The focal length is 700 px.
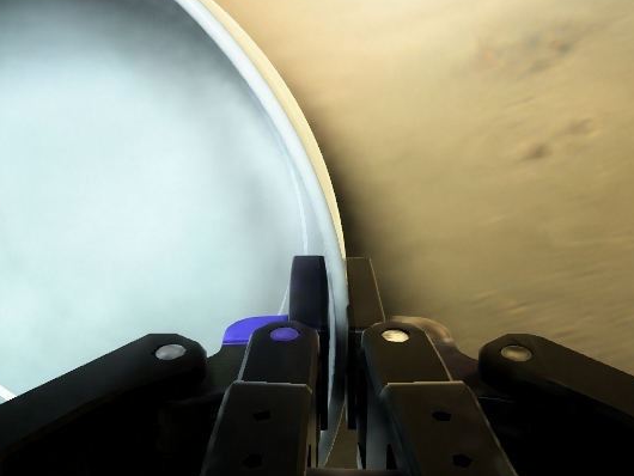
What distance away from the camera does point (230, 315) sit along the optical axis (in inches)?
8.15

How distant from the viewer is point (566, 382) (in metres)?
0.10

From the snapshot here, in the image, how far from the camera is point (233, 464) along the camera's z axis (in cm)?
7.8

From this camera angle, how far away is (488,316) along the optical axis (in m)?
0.21

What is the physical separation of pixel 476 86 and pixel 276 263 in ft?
0.24

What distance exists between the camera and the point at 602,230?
0.20m

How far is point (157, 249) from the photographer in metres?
0.20

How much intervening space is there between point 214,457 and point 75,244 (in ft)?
0.47

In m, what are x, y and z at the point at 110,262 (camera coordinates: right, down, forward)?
(-0.061, 0.007, 0.207)

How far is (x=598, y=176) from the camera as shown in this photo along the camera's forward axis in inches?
7.60

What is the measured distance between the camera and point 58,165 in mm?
200

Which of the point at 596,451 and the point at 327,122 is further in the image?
the point at 327,122

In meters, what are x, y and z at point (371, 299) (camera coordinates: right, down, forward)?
(0.011, 0.012, 0.137)

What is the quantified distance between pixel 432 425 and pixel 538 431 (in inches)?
1.68

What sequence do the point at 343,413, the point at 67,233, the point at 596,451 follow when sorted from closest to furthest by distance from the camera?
the point at 596,451
the point at 67,233
the point at 343,413

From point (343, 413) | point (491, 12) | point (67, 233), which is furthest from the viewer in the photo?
point (343, 413)

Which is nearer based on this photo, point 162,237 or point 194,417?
point 194,417

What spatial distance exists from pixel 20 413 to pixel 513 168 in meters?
0.15

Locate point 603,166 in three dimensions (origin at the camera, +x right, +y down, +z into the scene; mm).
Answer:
(78, -19, 192)

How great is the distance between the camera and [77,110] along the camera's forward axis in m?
0.19

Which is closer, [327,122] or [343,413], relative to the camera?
[327,122]

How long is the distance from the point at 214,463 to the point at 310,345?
3.7 centimetres

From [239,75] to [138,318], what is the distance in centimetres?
8.2
